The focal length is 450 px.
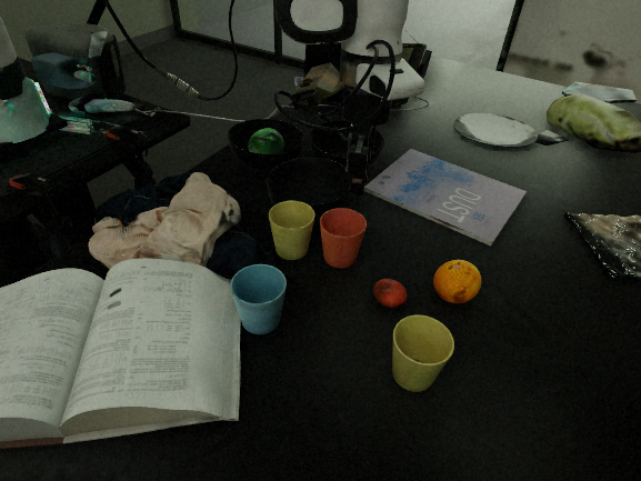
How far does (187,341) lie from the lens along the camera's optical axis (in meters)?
0.60

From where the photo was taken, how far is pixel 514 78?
1488mm

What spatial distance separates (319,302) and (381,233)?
211 mm

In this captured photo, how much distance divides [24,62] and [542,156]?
4.849ft

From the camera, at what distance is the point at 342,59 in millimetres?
630

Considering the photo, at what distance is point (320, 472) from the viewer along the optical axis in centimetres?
52.5

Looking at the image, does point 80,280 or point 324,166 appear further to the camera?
point 324,166

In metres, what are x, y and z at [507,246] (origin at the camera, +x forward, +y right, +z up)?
(0.841, 0.352, -0.010)

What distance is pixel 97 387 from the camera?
0.54 meters

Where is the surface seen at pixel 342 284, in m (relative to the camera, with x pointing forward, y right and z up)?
(0.749, 0.037, -0.074)

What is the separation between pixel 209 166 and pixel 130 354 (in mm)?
535

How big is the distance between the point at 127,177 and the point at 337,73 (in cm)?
182.4

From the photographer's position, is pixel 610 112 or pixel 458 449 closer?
pixel 458 449

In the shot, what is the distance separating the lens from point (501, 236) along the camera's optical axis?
86.2cm

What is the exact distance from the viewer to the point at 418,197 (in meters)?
0.93

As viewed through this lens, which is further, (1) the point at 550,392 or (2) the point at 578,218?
(2) the point at 578,218

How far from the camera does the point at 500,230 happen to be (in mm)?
857
